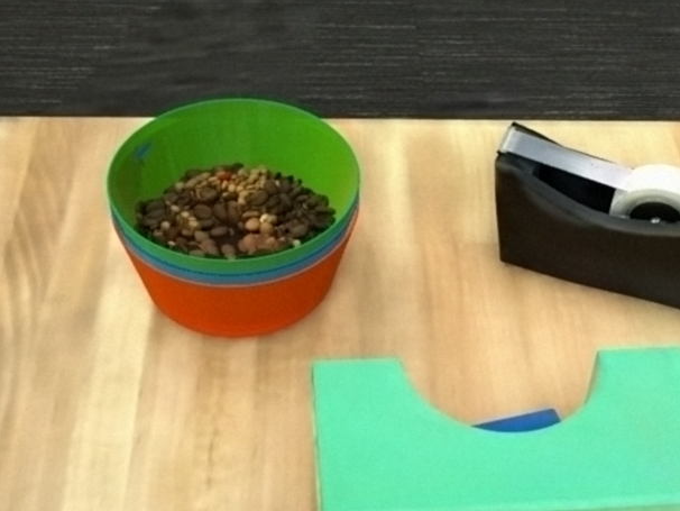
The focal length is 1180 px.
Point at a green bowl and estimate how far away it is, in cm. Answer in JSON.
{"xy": [282, 126], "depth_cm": 60.6}
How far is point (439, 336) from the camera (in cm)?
57.7
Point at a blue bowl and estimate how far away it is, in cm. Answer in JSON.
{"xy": [156, 264], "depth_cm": 53.2}
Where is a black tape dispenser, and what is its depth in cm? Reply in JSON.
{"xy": [558, 193], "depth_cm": 57.7}
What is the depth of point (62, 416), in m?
0.532
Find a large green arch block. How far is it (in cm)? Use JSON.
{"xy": [451, 480], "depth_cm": 42.4}
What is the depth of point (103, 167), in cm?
65.9
